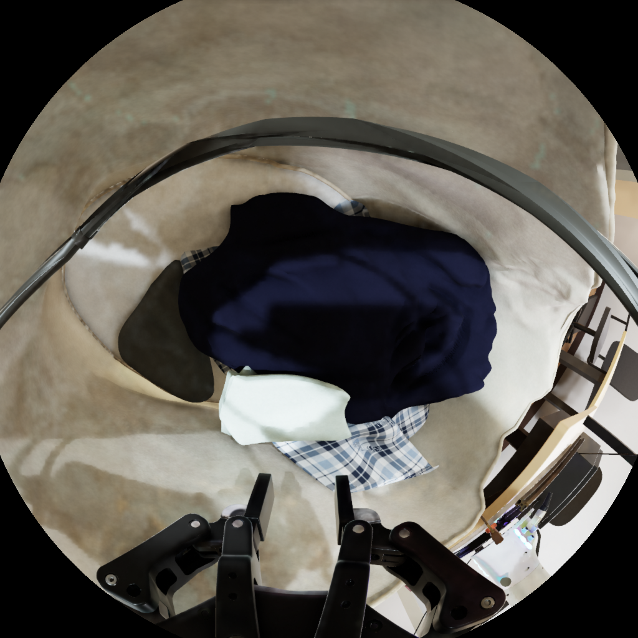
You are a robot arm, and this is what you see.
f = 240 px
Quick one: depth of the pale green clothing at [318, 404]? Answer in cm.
17.1
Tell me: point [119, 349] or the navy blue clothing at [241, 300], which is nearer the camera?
navy blue clothing at [241, 300]
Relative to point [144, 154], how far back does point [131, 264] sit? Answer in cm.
11.1
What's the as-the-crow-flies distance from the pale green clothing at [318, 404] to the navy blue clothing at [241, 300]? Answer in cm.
10.3
